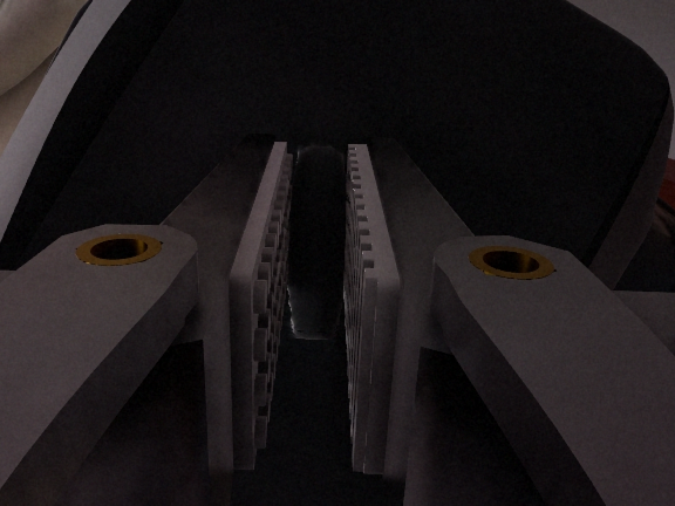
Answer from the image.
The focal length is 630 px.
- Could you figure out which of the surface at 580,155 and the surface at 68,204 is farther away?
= surface at 580,155
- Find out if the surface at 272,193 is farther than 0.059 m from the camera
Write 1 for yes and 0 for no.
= 1
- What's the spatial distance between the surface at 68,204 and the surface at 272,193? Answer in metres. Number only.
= 0.055
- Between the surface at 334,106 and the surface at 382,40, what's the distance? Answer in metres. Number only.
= 0.020
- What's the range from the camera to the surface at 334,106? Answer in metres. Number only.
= 0.118
